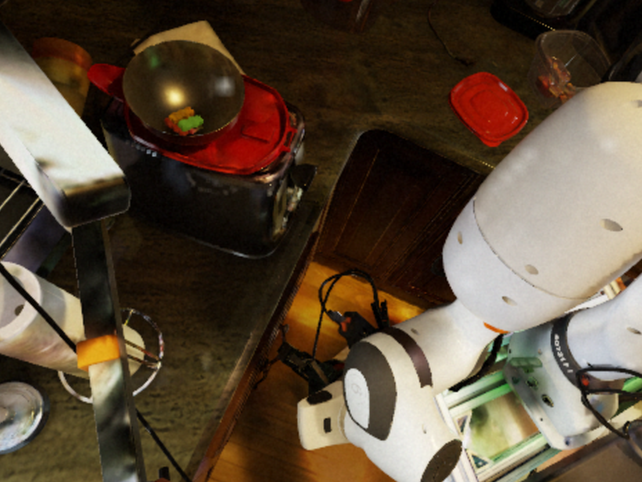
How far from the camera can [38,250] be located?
55.4 cm

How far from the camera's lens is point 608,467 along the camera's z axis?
673 mm

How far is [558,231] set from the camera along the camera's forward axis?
234mm

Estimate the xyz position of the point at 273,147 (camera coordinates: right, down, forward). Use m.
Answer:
(-0.055, -0.112, 0.526)

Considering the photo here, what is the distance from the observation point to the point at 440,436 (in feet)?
1.440

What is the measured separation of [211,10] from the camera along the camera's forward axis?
85.9 centimetres

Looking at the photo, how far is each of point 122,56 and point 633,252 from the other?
0.819 metres

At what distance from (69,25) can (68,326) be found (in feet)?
2.117

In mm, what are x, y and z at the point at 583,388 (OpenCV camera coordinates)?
(394, 221, 601)

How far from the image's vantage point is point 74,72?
688 mm

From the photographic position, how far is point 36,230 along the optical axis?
538 mm

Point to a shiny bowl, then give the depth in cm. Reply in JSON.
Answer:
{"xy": [184, 71], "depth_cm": 52.3}

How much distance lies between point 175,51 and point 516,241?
0.433 m

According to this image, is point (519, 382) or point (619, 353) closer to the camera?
point (619, 353)

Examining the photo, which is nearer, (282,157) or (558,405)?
(282,157)

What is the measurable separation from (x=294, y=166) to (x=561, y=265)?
15.75 inches

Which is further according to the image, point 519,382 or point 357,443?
point 519,382

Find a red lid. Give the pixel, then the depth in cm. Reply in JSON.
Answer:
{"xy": [496, 103], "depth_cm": 86.6}

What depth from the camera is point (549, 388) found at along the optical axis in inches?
26.06
